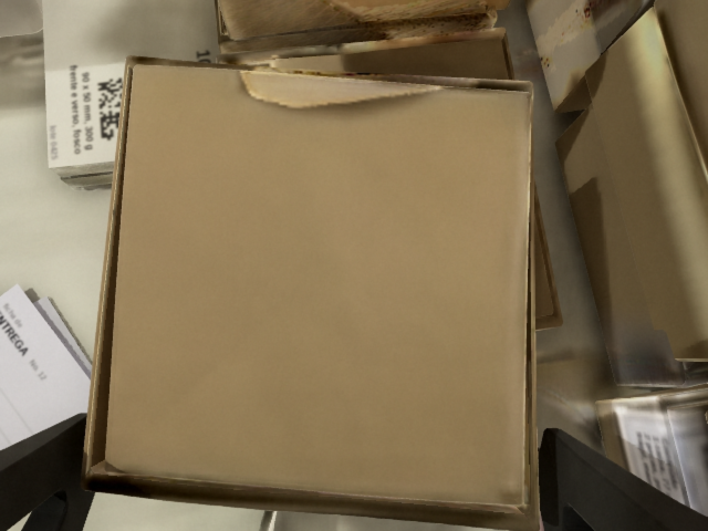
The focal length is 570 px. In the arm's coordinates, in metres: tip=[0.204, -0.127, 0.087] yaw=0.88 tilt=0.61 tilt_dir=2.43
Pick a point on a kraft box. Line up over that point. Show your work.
Kraft box: at (283, 222)
Spot straight below the gripper: (322, 437)
Error right in the picture ~ -0.008 m
Error up in the picture ~ 0.041 m
Picture right, in the arm's axes = (cos(yaw), sin(yaw)) = (cos(0.88), sin(0.88)) = (0.637, 0.771)
Picture up, in the arm's axes = (-sin(yaw), cos(yaw)) = (-0.771, 0.637)
Move = error right * picture right + error up * picture up = -0.008 * (0.637, 0.771) + 0.041 * (-0.771, 0.637) = (-0.037, 0.020) m
Goal = tip + move = (0.204, -0.127) + (-0.037, 0.020) = (0.167, -0.107) m
Distance to move = sqrt((-0.037)**2 + 0.020**2) = 0.042 m
Lined up before the move (within 0.02 m)? 0.042 >= 0.02, so no
